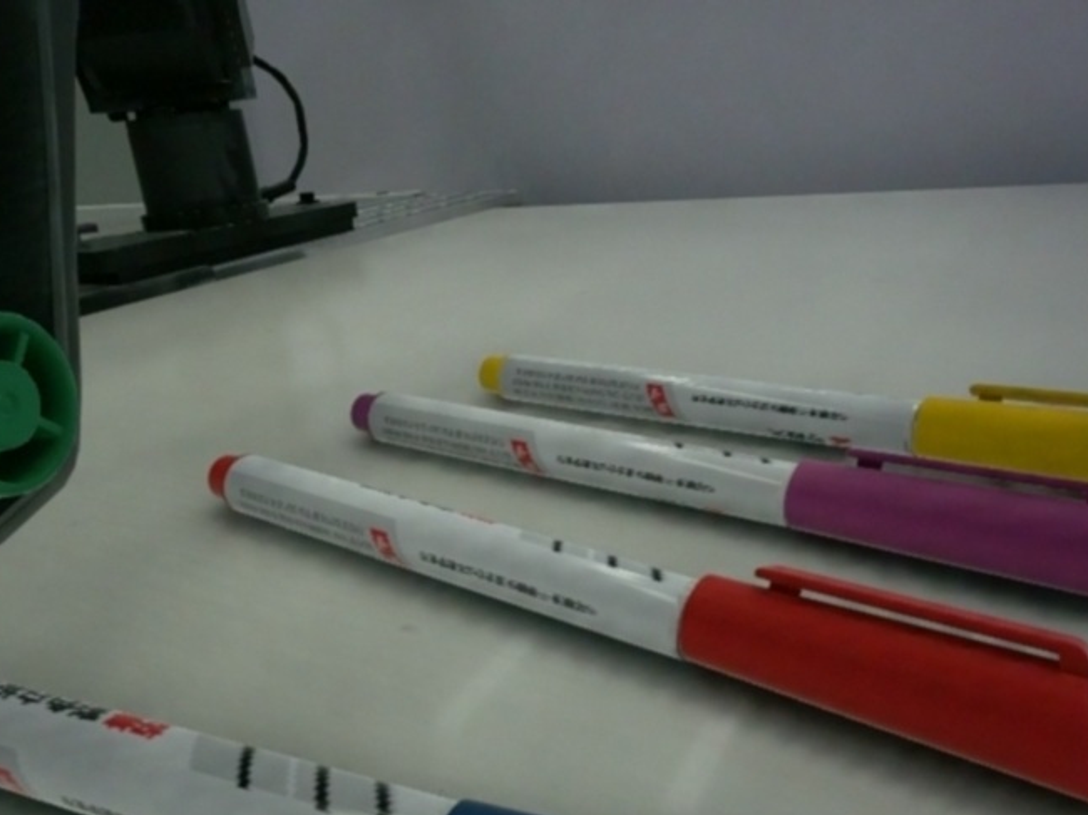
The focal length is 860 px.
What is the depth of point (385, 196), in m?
0.72
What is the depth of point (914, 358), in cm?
21.2
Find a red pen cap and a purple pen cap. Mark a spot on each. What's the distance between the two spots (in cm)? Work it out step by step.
Red pen cap: at (911, 691), depth ~ 8.5 cm
Purple pen cap: at (901, 504), depth ~ 12.0 cm
Gap across the image ~ 2.4 cm
Depth gap = 12.0 - 8.5 = 3.5 cm
Total distance = sqrt(gap across the image**2 + depth gap**2) = sqrt(2.4**2 + 3.5**2) = 4.2 cm
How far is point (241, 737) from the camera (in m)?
0.10
